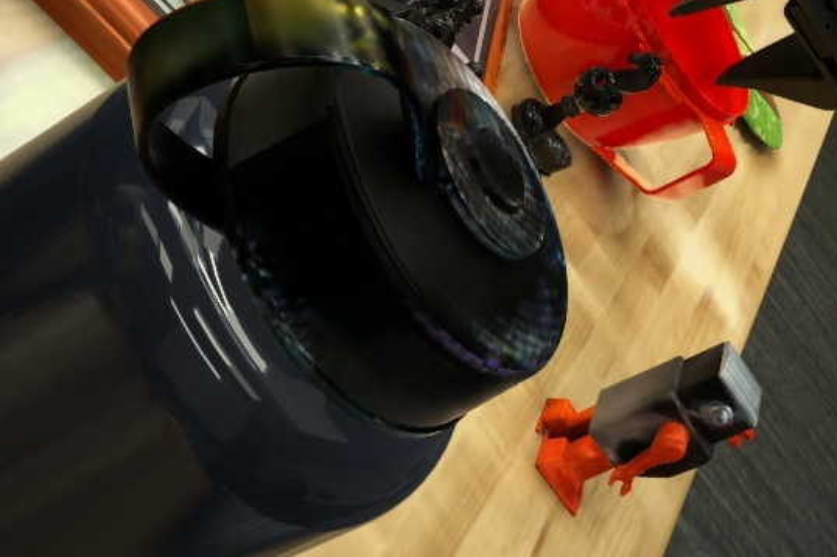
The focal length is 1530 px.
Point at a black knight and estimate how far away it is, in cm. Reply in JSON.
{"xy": [615, 86], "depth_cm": 78.2}
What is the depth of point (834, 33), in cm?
67.8
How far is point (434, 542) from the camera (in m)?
0.575
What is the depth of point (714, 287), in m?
0.942
